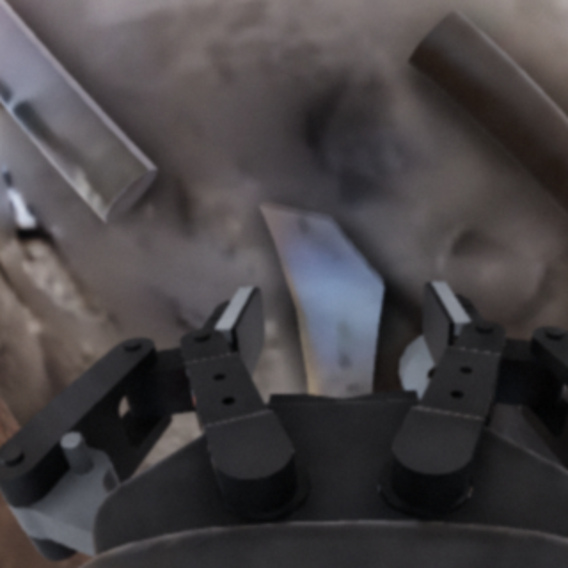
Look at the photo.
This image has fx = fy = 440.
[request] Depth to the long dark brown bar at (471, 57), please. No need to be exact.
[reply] Roughly 11cm.
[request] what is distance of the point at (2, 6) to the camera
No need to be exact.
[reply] 13cm.
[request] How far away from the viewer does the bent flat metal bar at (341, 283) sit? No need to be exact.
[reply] 16cm from the camera.
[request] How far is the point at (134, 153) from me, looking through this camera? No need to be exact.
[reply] The point at (134, 153) sits about 14cm away.
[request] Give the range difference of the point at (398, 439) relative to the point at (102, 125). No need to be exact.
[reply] Estimated -7cm.
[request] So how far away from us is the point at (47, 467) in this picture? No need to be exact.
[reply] About 7cm from the camera.
